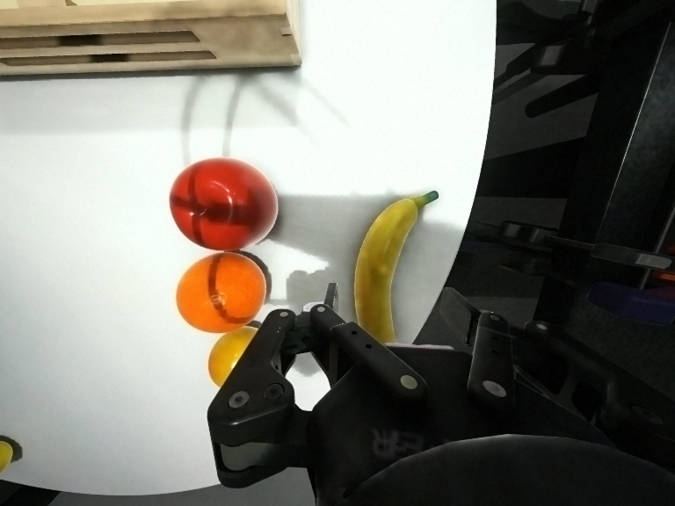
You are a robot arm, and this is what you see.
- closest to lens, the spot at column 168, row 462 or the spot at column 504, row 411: The spot at column 504, row 411.
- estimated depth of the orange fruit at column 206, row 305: 16 cm.
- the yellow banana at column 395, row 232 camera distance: 18 cm.
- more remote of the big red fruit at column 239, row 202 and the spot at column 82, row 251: The spot at column 82, row 251.
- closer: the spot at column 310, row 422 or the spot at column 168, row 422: The spot at column 310, row 422.
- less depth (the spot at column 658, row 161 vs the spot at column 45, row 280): The spot at column 658, row 161.
